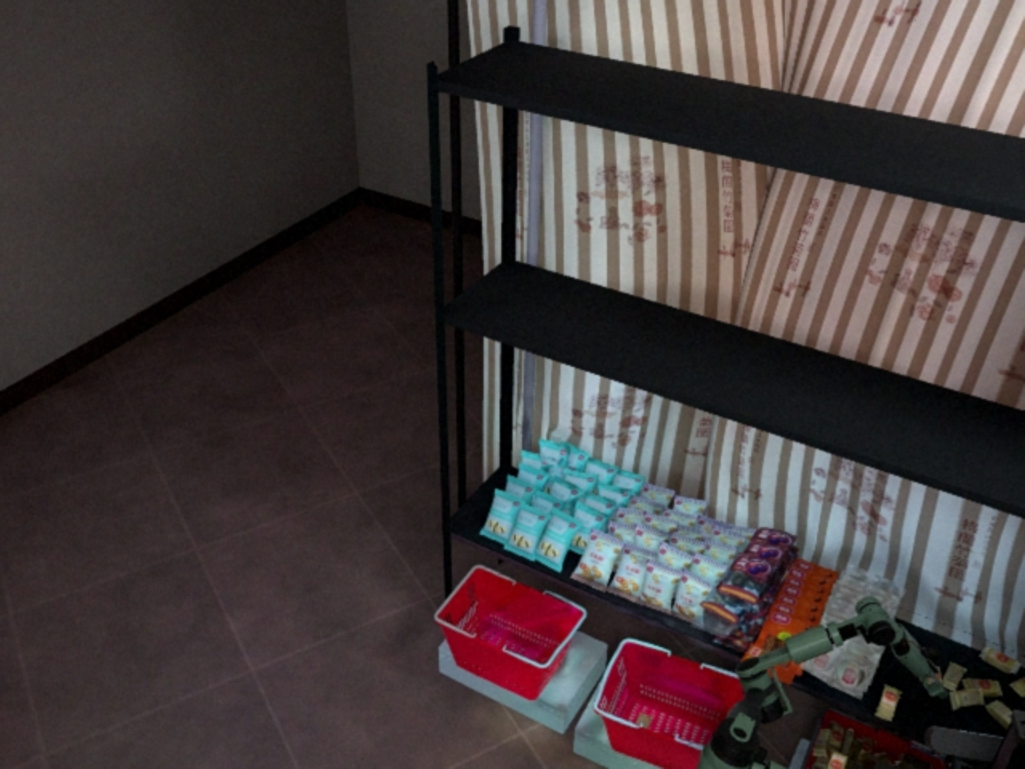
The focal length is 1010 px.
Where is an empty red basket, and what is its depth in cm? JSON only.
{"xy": [695, 676], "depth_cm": 274.8}
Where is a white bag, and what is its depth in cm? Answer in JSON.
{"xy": [667, 577], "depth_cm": 268.7}
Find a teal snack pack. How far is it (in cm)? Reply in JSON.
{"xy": [554, 473], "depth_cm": 306.4}
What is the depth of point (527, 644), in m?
3.04
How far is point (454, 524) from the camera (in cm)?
301.2
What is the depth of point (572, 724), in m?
2.95
